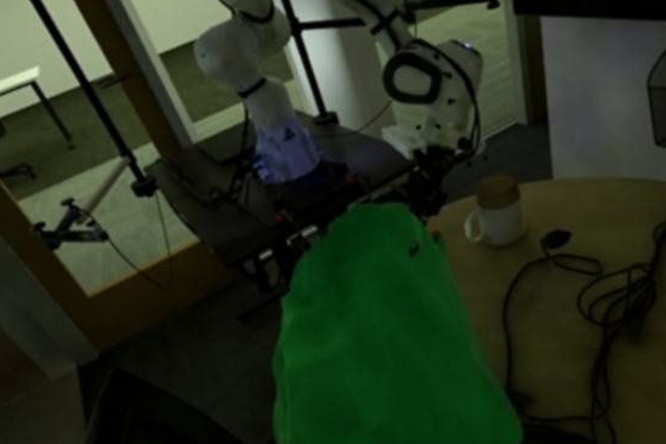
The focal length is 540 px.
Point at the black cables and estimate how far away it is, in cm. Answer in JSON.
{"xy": [641, 320], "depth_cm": 81.1}
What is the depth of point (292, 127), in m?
1.375
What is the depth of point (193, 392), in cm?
213.9
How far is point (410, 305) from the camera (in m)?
0.586
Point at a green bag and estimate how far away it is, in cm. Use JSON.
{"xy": [366, 419], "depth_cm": 56.5}
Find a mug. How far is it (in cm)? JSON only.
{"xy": [497, 215], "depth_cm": 104.3}
